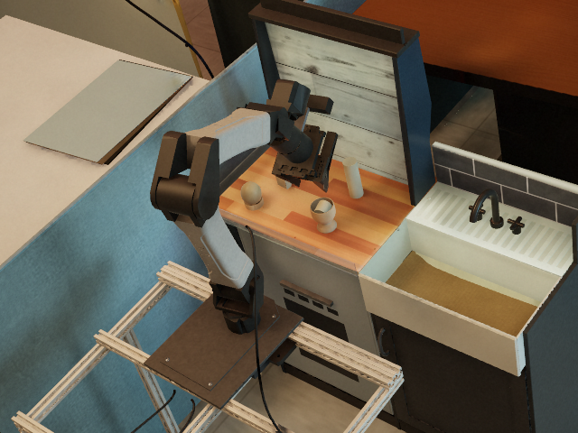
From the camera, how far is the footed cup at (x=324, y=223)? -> 7.1 ft
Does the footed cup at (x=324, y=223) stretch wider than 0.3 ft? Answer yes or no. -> no
